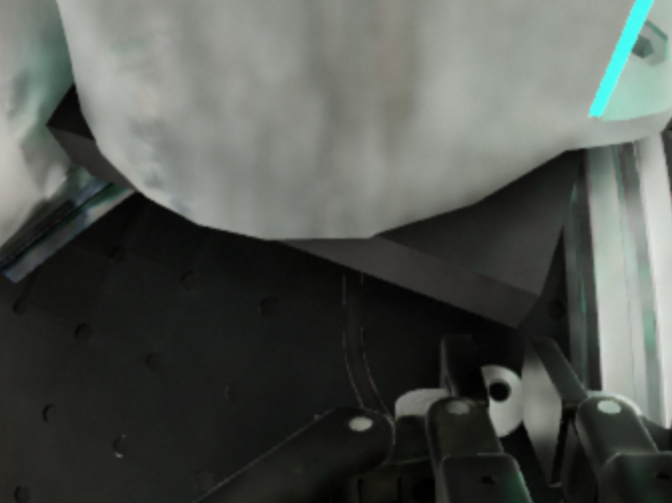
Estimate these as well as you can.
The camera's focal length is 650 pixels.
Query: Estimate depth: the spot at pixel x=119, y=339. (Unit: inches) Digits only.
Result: 7.0
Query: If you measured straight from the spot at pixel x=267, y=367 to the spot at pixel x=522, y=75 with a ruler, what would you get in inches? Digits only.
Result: 4.0
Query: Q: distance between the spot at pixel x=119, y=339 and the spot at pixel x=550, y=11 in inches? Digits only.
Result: 5.6
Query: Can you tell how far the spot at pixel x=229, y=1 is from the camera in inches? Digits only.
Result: 3.6
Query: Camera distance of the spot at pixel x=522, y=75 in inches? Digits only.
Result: 4.4
